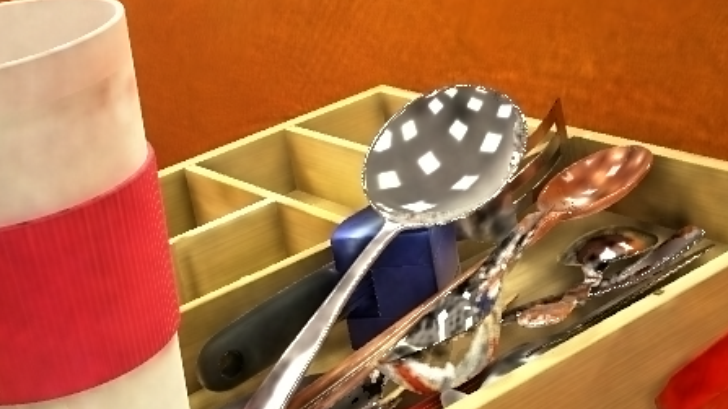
Query: What is the depth value of the copper-coloured spoon near (x=596, y=183)? I need it in centimetres.
Result: 62.2 cm
Query: Need depth of the point at (x=487, y=269) from the camera. I need it in centimetres.
Result: 55.0 cm
Query: please estimate depth for the teaspoon near (x=606, y=246)
I need it in centimetres.
Result: 58.1 cm
Query: Depth of the metal utensil near (x=468, y=126) from the viewer? I need it in centimetres.
Result: 59.1 cm
Query: How far off is the copper-coloured spoon near (x=596, y=183) from the metal utensil near (x=468, y=126)? I need it in centimetres.
Result: 7.0 cm
